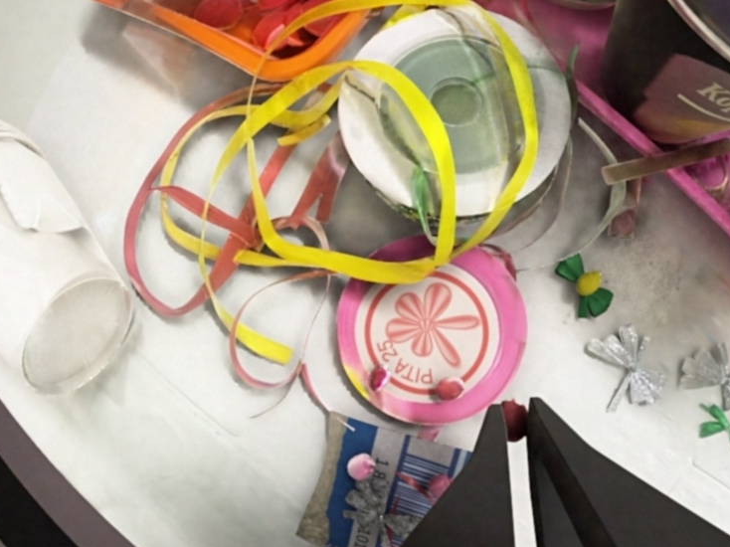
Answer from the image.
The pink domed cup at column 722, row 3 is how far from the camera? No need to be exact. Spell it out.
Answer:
six centimetres
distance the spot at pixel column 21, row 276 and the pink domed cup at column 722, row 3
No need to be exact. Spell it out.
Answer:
twenty-two centimetres
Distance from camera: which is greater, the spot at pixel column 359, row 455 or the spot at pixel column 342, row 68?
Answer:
the spot at pixel column 359, row 455
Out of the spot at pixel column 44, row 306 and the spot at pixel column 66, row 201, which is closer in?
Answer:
the spot at pixel column 44, row 306
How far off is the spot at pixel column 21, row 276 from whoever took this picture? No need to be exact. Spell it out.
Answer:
thirteen centimetres
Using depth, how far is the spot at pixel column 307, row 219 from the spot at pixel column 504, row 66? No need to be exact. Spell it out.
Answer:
nine centimetres
